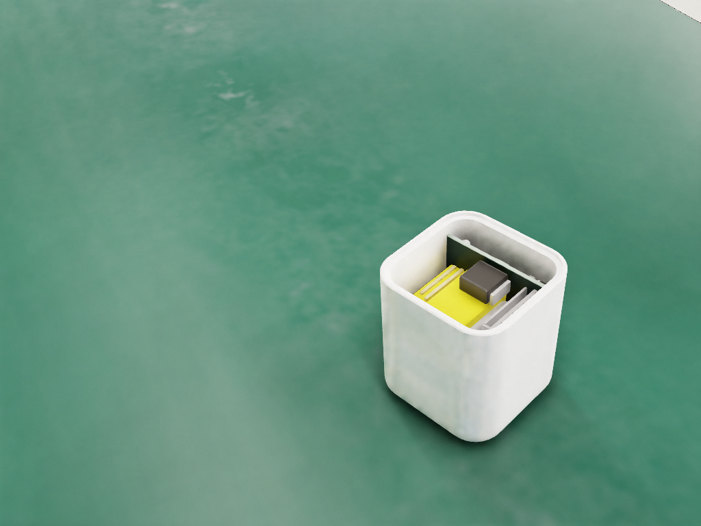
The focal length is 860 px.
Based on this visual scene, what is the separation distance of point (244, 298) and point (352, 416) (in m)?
0.056

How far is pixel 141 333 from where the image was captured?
24.9cm

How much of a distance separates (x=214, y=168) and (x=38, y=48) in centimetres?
13.7

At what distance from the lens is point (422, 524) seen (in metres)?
0.197

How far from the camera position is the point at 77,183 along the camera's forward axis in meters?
0.307

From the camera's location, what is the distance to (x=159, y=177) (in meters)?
0.307

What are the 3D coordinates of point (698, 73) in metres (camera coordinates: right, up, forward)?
(0.137, 0.075, 0.339)

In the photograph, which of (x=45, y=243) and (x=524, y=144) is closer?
(x=45, y=243)

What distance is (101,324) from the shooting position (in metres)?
0.252

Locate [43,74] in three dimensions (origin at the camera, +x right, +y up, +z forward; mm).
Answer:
(-132, 81, 369)

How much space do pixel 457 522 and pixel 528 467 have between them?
0.076ft

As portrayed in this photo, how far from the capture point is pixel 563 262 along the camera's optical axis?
202 millimetres

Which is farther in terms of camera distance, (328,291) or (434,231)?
(328,291)

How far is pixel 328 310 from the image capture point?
0.251 metres

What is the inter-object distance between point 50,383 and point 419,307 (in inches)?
4.29

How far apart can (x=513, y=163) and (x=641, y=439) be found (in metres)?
0.120

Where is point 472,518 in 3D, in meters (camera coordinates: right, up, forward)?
(0.028, -0.058, 0.198)

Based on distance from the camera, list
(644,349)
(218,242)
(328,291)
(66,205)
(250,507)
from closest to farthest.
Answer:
1. (250,507)
2. (644,349)
3. (328,291)
4. (218,242)
5. (66,205)

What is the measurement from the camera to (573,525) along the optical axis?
195 mm

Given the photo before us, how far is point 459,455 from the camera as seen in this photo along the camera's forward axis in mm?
211

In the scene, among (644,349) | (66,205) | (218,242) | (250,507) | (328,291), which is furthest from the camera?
(66,205)

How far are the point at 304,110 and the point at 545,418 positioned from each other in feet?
0.550

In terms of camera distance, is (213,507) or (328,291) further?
(328,291)
